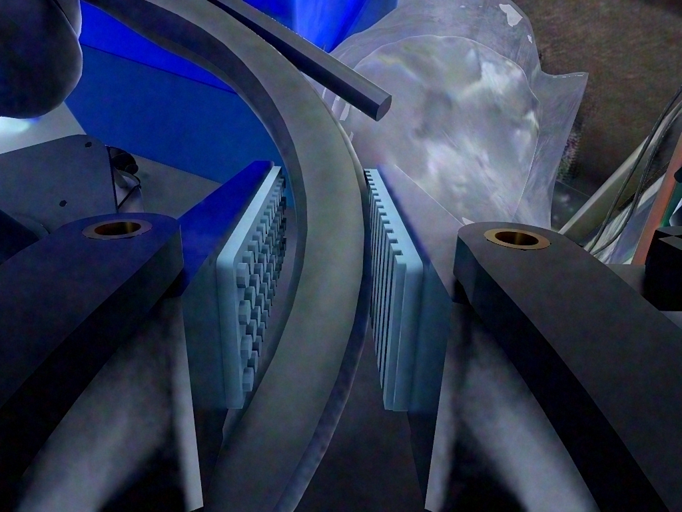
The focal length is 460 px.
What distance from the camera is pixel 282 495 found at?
66 millimetres

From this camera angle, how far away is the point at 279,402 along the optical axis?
0.07 metres

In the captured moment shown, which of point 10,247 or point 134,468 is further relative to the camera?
point 10,247

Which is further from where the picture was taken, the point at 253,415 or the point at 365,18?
the point at 365,18

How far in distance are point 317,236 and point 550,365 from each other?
0.205 ft

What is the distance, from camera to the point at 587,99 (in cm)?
82.8

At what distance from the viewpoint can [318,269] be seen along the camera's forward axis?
0.268 ft

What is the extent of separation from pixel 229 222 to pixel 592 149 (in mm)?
1007

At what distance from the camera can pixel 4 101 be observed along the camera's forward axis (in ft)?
0.44

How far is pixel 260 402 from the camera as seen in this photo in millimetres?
71

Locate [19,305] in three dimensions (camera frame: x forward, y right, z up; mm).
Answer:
(29, -20, -3)

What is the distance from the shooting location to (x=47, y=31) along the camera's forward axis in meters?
0.12

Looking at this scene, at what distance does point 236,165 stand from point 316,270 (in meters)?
0.96

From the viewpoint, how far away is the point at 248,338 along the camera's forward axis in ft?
0.20

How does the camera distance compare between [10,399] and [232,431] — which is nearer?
[10,399]

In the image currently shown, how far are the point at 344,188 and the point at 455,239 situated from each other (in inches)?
1.43

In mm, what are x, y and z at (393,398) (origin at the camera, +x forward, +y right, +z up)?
(62, 7, -19)
